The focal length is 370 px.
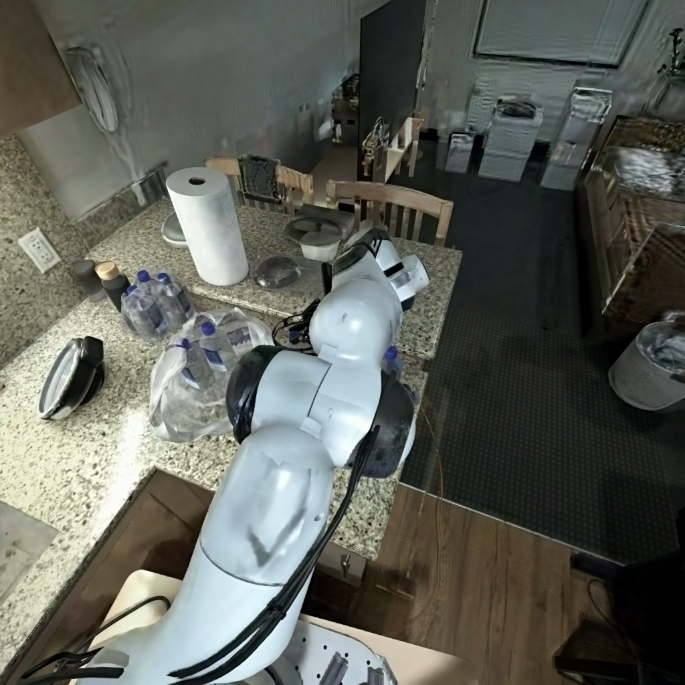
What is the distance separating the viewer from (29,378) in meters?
1.057

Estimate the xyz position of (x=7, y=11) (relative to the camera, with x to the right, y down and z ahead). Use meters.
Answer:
(-0.595, -0.587, 0.657)

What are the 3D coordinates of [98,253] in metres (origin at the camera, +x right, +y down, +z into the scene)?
(-0.820, -0.300, 1.242)

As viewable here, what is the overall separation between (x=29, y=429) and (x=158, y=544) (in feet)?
1.506

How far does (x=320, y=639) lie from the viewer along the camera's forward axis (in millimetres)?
678

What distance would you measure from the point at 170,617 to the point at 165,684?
0.044m

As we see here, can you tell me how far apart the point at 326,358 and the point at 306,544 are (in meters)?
0.183

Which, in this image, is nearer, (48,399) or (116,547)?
(116,547)

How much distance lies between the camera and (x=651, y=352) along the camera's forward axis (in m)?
1.842

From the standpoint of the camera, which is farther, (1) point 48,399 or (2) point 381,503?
(1) point 48,399

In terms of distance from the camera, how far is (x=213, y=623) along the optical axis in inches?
11.47

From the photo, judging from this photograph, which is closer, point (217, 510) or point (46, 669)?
point (217, 510)

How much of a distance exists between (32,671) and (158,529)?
2.344ft

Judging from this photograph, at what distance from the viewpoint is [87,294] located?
4.032 ft

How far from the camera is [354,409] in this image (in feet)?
1.227

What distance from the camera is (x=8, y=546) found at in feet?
3.001

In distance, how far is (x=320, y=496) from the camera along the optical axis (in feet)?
1.040
